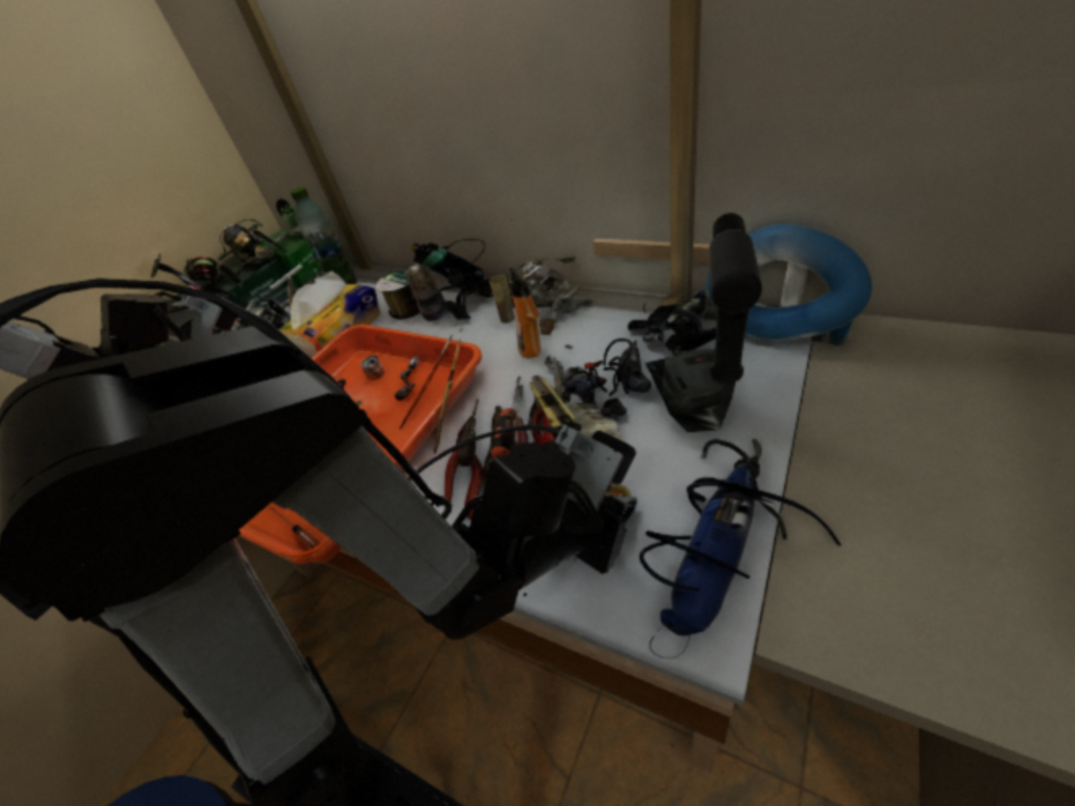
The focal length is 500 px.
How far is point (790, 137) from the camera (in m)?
0.658
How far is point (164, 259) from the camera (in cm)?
105.3
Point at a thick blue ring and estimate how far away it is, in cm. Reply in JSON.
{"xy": [799, 254], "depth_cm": 69.6}
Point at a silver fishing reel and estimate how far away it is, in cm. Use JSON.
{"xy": [541, 280], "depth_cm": 85.5}
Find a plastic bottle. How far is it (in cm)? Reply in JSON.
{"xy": [333, 252], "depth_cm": 106.6}
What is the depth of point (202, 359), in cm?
23.2
